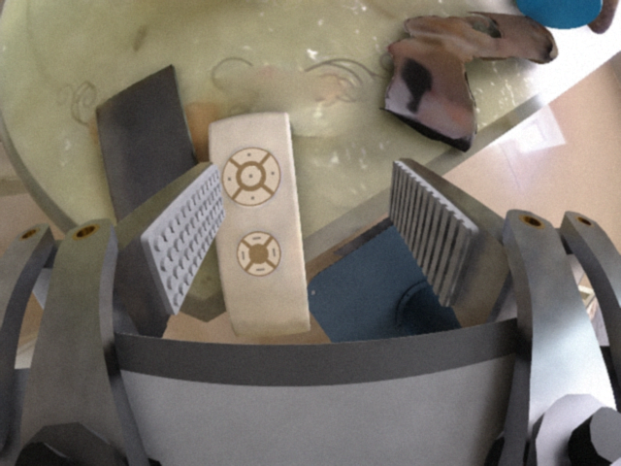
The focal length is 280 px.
### What's the camera's distance to the spot at pixel <209, 319>? Use a full sentence.
The estimated depth of the spot at pixel <209, 319> from the camera is 0.18 m.

### I'm trying to figure out if the crumpled brown cloth @ <419, 90> or the spot at pixel <412, 332> is closer to the camera. Which? Use a full sentence.
Of the two, the crumpled brown cloth @ <419, 90> and the spot at pixel <412, 332>, the one nearest the camera is the crumpled brown cloth @ <419, 90>.

### How far is the cream remote control @ <263, 294> to the spot at pixel <87, 195>? Use a full sentence.
The vector from the cream remote control @ <263, 294> to the spot at pixel <87, 195> has a length of 0.15 m.

### If I'm looking through this camera, how far away is the cream remote control @ <263, 294>? Use a full sentence.
From the look of it, the cream remote control @ <263, 294> is 0.15 m from the camera.

### How much distance separates the camera from the spot at pixel <402, 1>? Use a full sentence.
The camera is separated from the spot at pixel <402, 1> by 0.16 m.

### Camera-to-spot at pixel <308, 17> range? Use a full sentence.
The spot at pixel <308, 17> is at a depth of 0.16 m.

